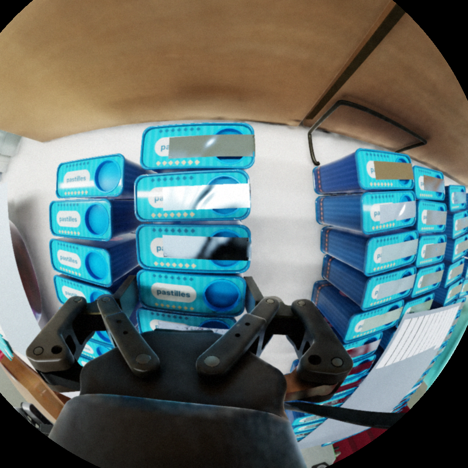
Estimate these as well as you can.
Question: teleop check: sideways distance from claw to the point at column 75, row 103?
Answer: It comes to 12.6 cm to the left.

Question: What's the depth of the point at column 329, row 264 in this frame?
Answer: 19.3 cm.

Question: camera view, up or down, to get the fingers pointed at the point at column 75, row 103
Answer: Direction: up.

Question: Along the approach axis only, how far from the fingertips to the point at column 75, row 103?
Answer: Roughly 1.6 cm.

